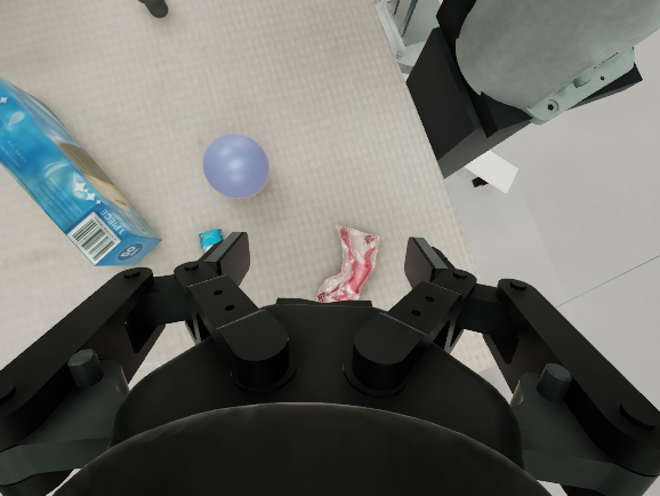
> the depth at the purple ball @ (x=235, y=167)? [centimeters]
24.6 centimeters.
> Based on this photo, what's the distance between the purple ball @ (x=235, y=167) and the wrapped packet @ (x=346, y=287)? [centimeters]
16.0 centimeters.
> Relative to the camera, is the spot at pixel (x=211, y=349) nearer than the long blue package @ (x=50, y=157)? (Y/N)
Y.
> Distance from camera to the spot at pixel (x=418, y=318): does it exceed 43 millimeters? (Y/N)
Y.
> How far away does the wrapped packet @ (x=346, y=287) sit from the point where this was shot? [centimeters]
29.0 centimeters.
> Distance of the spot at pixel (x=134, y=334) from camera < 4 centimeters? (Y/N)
N.
